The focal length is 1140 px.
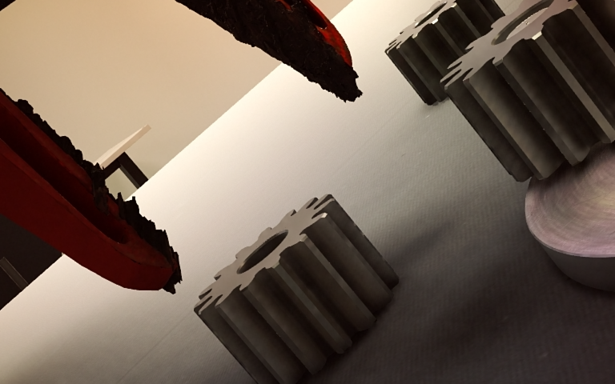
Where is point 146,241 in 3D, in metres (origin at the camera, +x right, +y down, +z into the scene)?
(-0.032, 0.010, 0.229)

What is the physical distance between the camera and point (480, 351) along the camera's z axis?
202 millimetres

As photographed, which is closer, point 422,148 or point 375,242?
point 375,242

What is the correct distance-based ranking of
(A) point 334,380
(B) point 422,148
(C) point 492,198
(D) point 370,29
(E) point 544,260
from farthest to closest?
(D) point 370,29, (B) point 422,148, (C) point 492,198, (A) point 334,380, (E) point 544,260

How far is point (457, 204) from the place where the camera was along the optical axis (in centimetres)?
28.7

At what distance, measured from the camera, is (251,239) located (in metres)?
0.437

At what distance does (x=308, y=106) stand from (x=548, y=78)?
0.440m

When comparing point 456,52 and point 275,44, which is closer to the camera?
point 275,44

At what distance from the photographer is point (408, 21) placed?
2.176 ft

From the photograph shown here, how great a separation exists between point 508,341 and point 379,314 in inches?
2.49

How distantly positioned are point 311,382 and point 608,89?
9.0 cm

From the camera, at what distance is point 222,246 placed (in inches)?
18.37

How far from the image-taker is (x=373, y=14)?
2.748 ft

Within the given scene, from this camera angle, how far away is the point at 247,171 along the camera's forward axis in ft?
1.979

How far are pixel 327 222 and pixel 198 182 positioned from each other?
0.466 meters

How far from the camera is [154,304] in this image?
0.463m

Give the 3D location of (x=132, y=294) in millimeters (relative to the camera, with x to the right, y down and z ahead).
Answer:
(-80, 47, 523)
